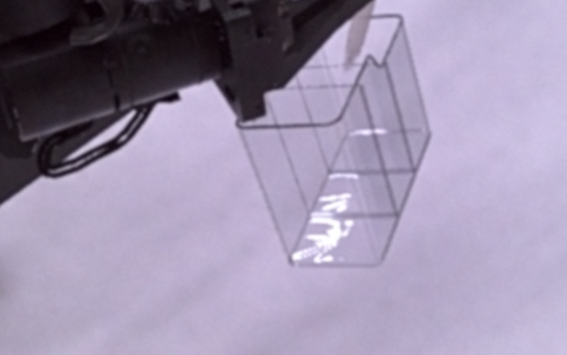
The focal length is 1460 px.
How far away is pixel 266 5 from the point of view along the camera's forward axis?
699 mm

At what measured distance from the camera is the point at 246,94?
715mm

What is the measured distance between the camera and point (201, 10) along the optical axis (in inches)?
27.89

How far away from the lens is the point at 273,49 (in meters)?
0.735

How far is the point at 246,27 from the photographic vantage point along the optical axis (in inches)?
27.27

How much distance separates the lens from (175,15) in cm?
69.9

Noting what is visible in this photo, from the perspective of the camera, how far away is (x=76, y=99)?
2.321 feet

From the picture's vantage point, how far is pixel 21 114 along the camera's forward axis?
70.1cm
